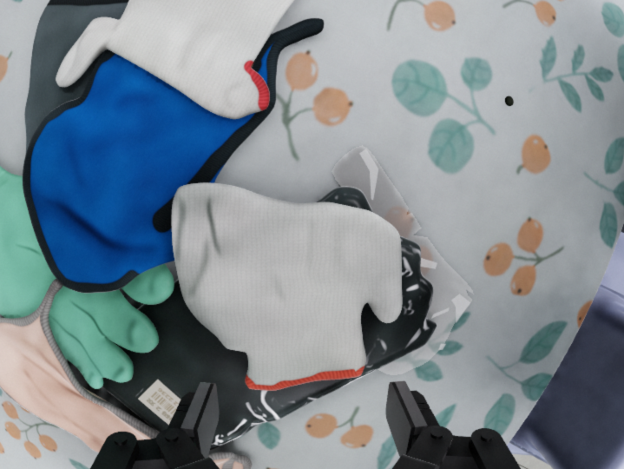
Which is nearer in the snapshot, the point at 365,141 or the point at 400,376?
the point at 365,141

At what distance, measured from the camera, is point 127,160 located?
7.42 inches

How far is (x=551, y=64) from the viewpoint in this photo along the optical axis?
0.647 ft

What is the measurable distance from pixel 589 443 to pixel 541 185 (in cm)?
32.2

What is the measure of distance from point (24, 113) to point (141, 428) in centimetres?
22.6

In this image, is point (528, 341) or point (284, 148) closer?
point (284, 148)

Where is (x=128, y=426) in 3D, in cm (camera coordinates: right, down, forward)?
(-12.6, 13.6, 21.8)

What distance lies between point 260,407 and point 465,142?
20.3cm

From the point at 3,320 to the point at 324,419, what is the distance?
0.787 ft

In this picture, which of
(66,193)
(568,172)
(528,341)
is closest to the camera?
(66,193)

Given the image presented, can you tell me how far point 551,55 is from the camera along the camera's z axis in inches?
7.72

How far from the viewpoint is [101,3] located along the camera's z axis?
0.583 ft

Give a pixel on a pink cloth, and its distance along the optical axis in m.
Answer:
(38, 360), 0.211 m

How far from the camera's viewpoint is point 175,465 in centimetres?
10.2

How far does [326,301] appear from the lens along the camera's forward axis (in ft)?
0.633

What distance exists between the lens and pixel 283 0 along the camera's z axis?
178mm

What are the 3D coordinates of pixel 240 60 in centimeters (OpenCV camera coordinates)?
(-3.7, -9.1, 18.0)

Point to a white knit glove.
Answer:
(295, 265)

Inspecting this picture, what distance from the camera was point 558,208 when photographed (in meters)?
0.214
